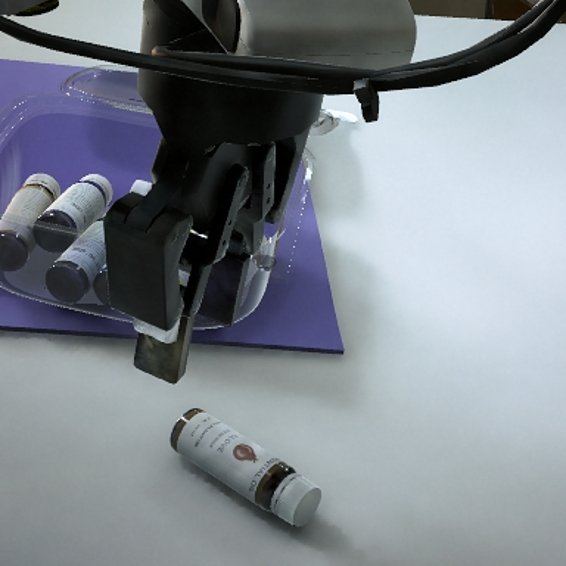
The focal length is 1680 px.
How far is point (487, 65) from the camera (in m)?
0.51
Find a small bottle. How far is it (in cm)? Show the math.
Location: (204, 442)
Endpoints: (216, 477), (243, 436)
Size in pixels = √((243 − 216)² + (477 − 436)²) = 49 px
Actual size ≈ 2.3 cm
Depth = focal length × actual size ÷ size in pixels = 1680 × 2.3 ÷ 49 = 78.9 cm
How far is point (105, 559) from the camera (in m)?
0.74
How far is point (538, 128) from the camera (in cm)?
121.0
